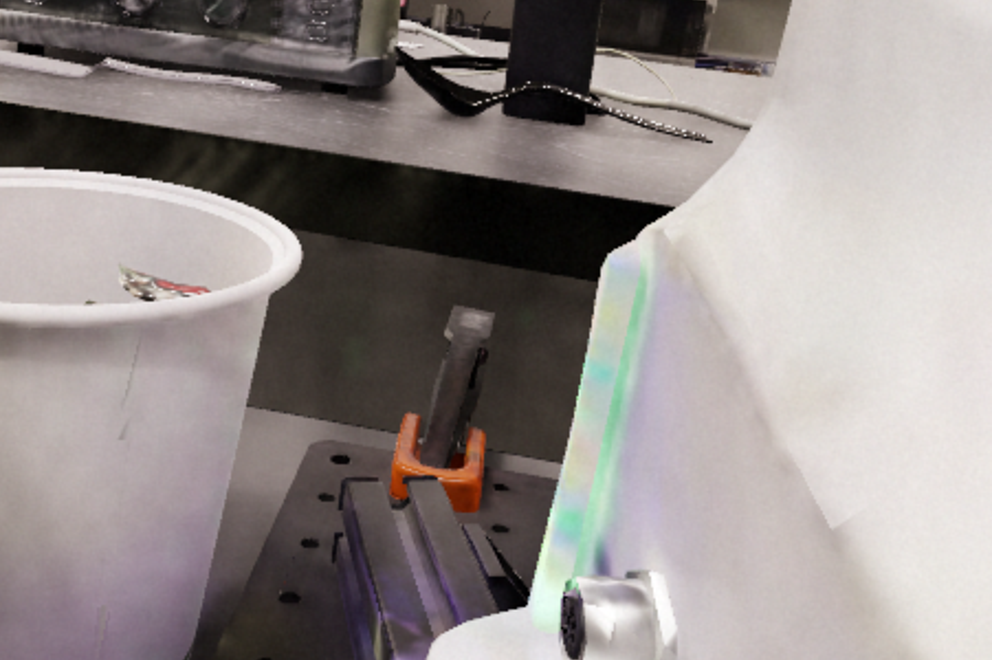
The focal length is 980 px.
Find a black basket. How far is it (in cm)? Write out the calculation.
Position in the image: (555, 34)
Opposite edges: (512, 19), (598, 27)
Apparent size = √((598 - 512)² + (27 - 19)²) = 86 px
Physical size ≈ 5.6 cm
Distance = focal length · physical size / apparent size = 980 · 5.6 / 86 = 63.8 cm
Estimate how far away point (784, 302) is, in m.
0.114
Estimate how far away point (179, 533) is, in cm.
17.7
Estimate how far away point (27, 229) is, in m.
0.218
